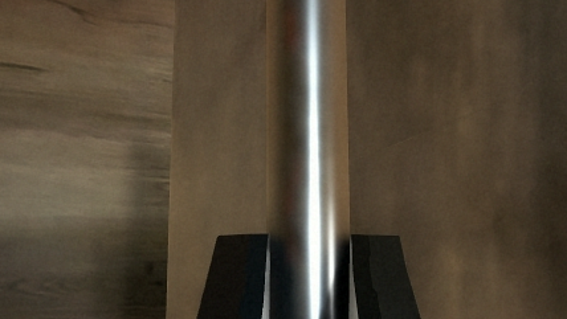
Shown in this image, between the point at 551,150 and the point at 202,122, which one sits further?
the point at 202,122

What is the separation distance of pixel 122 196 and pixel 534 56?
65.8 cm

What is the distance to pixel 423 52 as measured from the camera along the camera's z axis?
12.1cm

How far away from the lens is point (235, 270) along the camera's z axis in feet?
0.272

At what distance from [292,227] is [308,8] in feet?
0.102

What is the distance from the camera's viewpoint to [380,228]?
0.131 metres

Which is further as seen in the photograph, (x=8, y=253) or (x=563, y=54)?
(x=8, y=253)

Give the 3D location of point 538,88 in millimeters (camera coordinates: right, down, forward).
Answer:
(35, -10, 91)

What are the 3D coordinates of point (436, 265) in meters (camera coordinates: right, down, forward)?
(0.026, 0.018, 0.112)

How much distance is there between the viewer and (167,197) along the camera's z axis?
0.732 m

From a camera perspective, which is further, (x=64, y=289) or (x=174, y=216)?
(x=64, y=289)

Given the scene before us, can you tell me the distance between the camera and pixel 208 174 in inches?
10.49

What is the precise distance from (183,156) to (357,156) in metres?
0.183

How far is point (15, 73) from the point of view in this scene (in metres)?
0.702

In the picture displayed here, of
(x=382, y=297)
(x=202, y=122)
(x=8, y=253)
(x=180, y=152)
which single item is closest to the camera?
(x=382, y=297)

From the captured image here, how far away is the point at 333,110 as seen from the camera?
0.307 ft

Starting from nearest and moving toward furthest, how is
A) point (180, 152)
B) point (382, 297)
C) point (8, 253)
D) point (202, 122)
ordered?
point (382, 297) → point (202, 122) → point (180, 152) → point (8, 253)

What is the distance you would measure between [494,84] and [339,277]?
0.125 feet

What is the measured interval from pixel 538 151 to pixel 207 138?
7.62 inches

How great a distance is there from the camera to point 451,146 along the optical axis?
11.0 cm

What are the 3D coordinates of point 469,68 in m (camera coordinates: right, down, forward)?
(0.030, -0.015, 0.107)

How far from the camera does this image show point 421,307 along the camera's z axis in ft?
0.376
